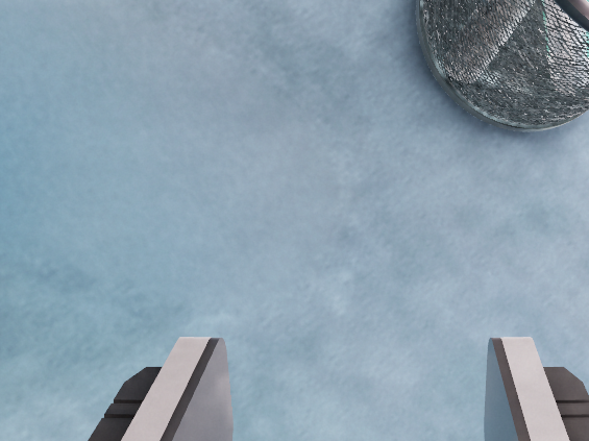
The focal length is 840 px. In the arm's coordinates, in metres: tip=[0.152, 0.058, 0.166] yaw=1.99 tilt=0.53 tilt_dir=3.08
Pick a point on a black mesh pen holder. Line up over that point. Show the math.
Black mesh pen holder: at (520, 96)
Going straight down, the gripper lands at: (260, 367)
Error right in the image ≈ 0.083 m
Error up in the image ≈ 0.091 m
Image right, in the arm's axes = (cos(yaw), sin(yaw)) = (cos(1.99), sin(1.99)) = (-0.407, 0.913)
Image up, in the arm's axes = (-sin(yaw), cos(yaw)) = (-0.913, -0.407)
Move = error right × image right + error up × image up = 0.083 × (-0.407, 0.913) + 0.091 × (-0.913, -0.407) = (-0.117, 0.039) m
Target = tip + move = (0.152, 0.058) + (-0.117, 0.039) = (0.035, 0.097) m
Distance to move = √((-0.117)² + 0.039²) = 0.123 m
Lined up before the move (within 0.02 m)? 0.123 ≥ 0.02, so no
